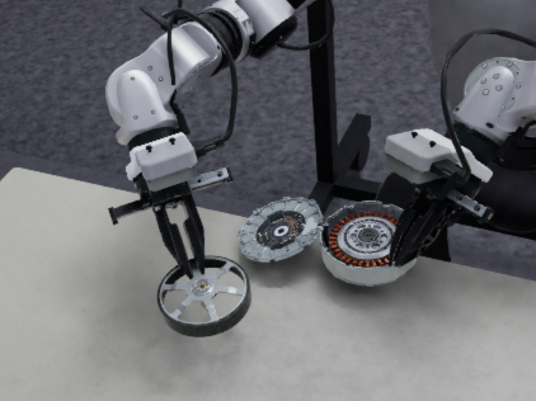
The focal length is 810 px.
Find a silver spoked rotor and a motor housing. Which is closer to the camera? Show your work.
Silver spoked rotor: pixel (207, 283), depth ≈ 73.4 cm
Motor housing: pixel (377, 225), depth ≈ 80.9 cm
Depths: 73.4 < 80.9
Closer: silver spoked rotor
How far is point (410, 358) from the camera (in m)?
0.730
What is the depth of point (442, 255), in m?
1.058
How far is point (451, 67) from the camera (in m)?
0.875
